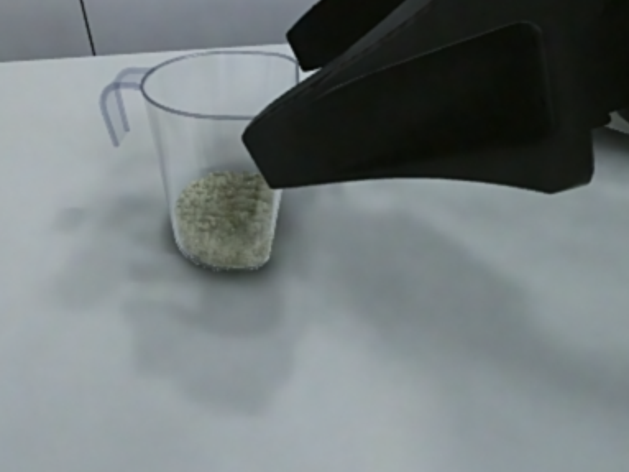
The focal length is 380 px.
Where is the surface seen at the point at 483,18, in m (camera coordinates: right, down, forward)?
(0.027, -0.037, 0.073)

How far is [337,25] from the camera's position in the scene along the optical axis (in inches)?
7.23

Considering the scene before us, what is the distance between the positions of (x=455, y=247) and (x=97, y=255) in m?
0.177

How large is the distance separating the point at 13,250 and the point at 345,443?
17.1 cm

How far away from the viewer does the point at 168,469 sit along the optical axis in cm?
10.9

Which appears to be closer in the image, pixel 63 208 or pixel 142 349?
pixel 142 349

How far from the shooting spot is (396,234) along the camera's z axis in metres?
0.211

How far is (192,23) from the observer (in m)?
0.435

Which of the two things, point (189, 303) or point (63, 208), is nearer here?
point (189, 303)

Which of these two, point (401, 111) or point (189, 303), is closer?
point (401, 111)

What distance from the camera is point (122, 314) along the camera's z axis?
14.5 centimetres

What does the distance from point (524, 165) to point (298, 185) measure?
53mm

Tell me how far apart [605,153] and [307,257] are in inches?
9.18

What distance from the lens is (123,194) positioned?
0.204 metres

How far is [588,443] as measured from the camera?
0.474 feet

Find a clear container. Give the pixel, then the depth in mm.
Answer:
[206, 171], 133 mm

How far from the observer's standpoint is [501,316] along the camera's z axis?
0.589 ft

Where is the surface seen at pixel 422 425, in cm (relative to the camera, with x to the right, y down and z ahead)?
(3.2, 6.3, 13.7)
